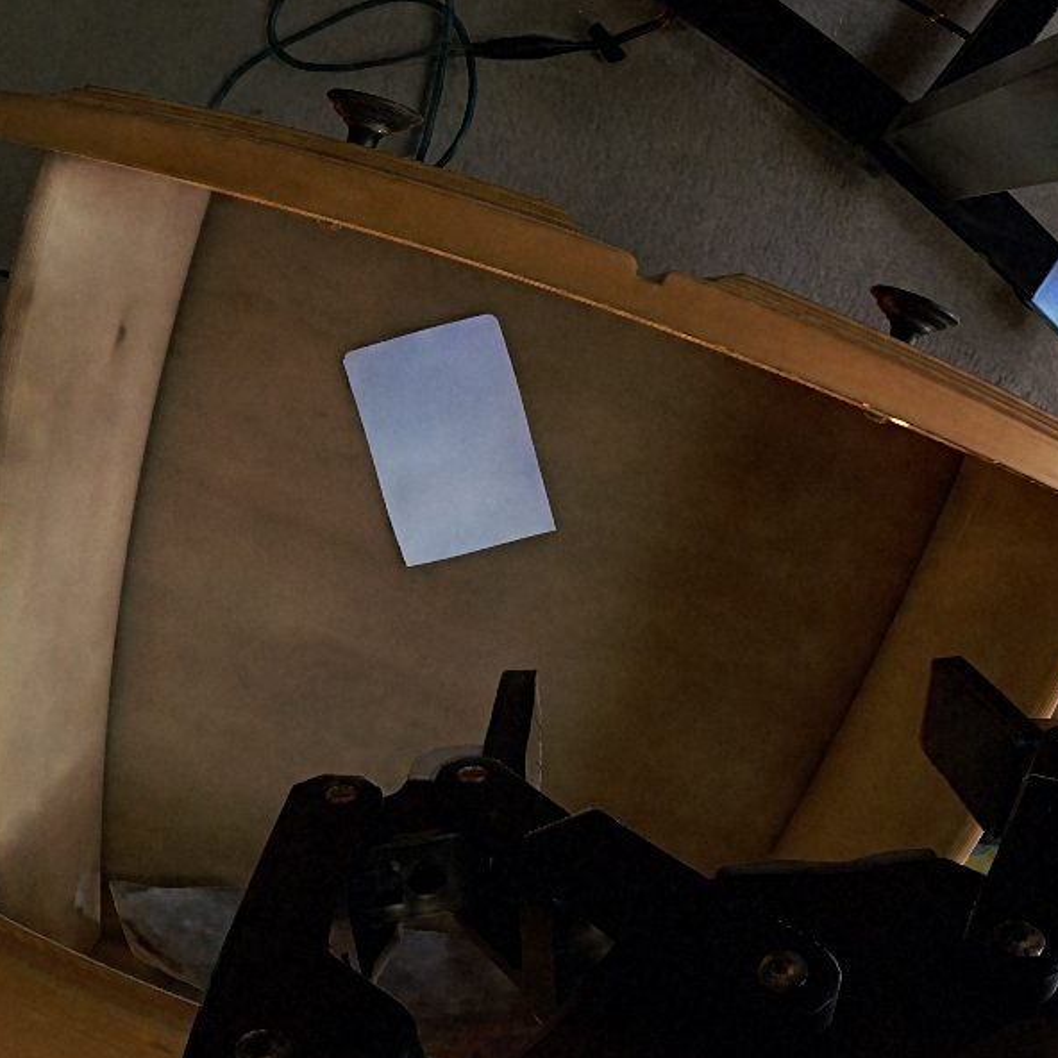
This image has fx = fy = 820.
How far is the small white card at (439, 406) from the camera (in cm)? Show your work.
True size ≈ 8.6 cm
Endpoints: (418, 330), (480, 549)
Apparent size = √((480 - 418)² + (549 - 330)²) = 228 px
Depth = focal length · true size / apparent size = 820 · 8.6 / 228 = 30.9 cm
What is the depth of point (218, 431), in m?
0.297
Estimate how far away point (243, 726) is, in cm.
33.2
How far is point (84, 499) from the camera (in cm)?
25.4
